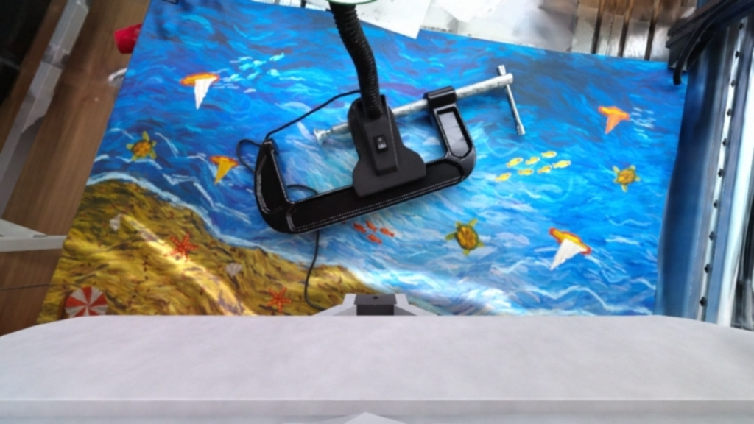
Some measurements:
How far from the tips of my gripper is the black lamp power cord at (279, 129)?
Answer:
Something like 30.4 cm.
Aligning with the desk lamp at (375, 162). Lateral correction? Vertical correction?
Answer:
Move 0.1 cm left and 10.4 cm up.
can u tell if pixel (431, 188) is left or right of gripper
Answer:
Right, that's it.
